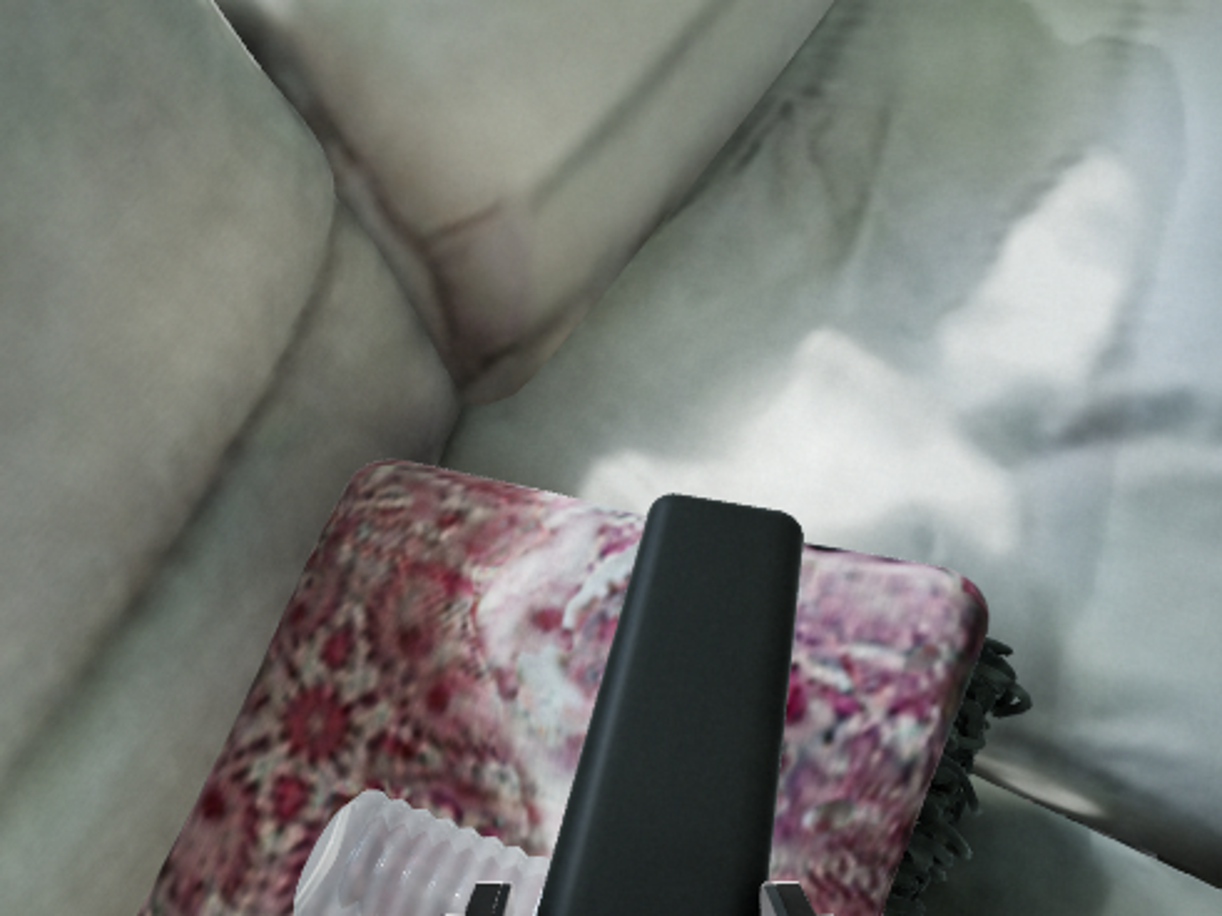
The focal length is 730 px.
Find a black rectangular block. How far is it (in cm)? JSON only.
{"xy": [680, 725], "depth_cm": 14.6}
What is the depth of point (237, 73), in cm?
37.1
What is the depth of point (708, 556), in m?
0.171
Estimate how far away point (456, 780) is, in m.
0.337
